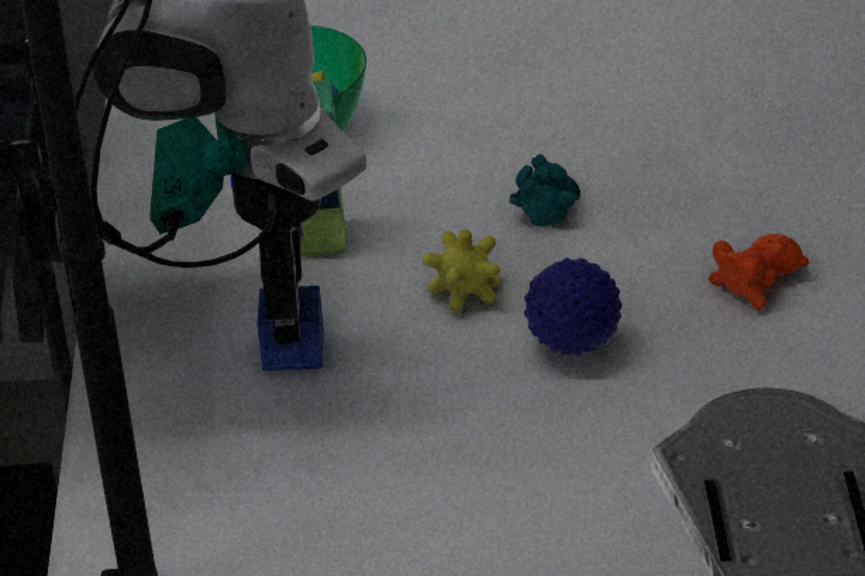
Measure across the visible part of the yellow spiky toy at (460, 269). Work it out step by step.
Physical span: about 5.5 cm
Endpoints: (438, 273), (497, 265)
Span in pixels = sqrt((497 - 438)^2 + (273 - 265)^2) = 60 px
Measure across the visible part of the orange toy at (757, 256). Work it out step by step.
Physical span: about 7.3 cm
Endpoints: (726, 287), (781, 234)
Span in pixels = sqrt((781 - 726)^2 + (287 - 234)^2) = 76 px
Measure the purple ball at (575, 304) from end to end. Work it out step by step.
Physical span: about 8.4 cm
Endpoints: (534, 336), (611, 278)
Span in pixels = sqrt((611 - 534)^2 + (336 - 278)^2) = 96 px
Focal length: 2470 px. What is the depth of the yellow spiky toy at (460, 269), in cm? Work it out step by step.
Distance = focal length * physical span / span in pixels = 2470 * 5.5 / 60 = 226.4 cm
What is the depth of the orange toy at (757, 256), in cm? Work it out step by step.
Distance = focal length * physical span / span in pixels = 2470 * 7.3 / 76 = 237.2 cm
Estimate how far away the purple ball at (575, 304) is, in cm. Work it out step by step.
Distance = focal length * physical span / span in pixels = 2470 * 8.4 / 96 = 216.1 cm
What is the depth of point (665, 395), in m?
2.136
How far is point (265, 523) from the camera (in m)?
2.043
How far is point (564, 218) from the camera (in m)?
2.350
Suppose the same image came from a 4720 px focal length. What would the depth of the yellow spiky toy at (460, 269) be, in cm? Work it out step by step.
Distance = focal length * physical span / span in pixels = 4720 * 5.5 / 60 = 432.7 cm
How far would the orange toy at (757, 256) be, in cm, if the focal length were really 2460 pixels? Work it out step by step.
Distance = focal length * physical span / span in pixels = 2460 * 7.3 / 76 = 236.3 cm
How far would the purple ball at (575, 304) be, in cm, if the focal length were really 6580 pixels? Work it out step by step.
Distance = focal length * physical span / span in pixels = 6580 * 8.4 / 96 = 575.8 cm
